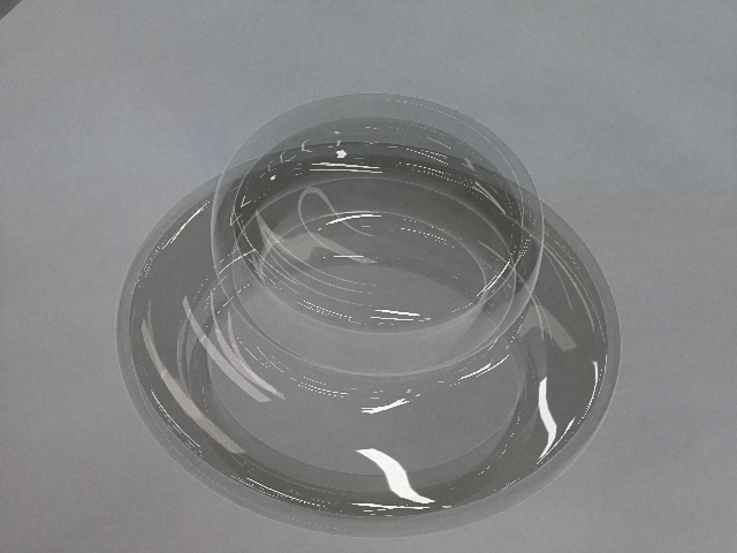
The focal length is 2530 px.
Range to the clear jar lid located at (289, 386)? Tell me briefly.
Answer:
Around 46.5 centimetres.
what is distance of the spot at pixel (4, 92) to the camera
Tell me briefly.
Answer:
Maybe 55.4 centimetres.
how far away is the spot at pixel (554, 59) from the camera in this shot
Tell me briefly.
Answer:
Approximately 57.1 centimetres.
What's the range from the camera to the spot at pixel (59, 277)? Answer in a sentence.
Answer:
The spot at pixel (59, 277) sits about 51.8 centimetres away.
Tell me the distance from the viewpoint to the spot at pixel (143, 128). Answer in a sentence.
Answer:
It's about 54.9 centimetres away.
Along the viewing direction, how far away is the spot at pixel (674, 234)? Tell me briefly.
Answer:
Roughly 53.6 centimetres.
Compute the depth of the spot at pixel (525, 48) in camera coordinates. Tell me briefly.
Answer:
About 57.3 centimetres.
